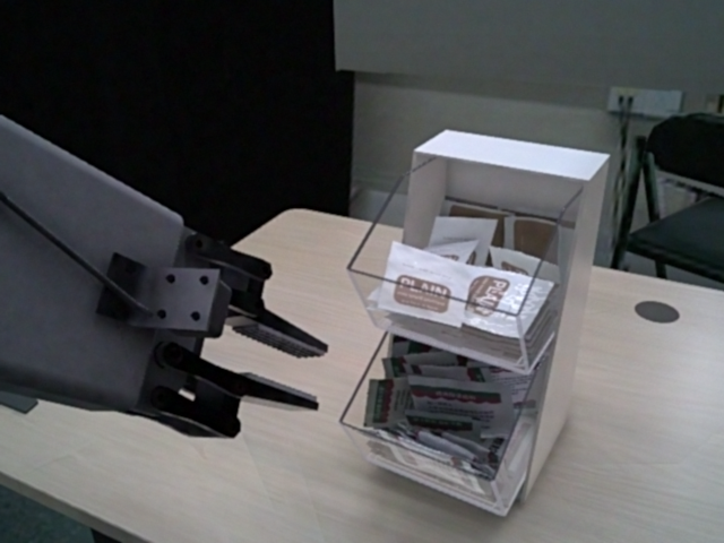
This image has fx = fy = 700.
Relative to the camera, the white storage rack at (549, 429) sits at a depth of 573 mm.
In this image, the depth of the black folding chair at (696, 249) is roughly 1527 mm.
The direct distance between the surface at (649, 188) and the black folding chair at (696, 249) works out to 179 mm.
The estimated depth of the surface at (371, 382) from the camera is 525 mm.
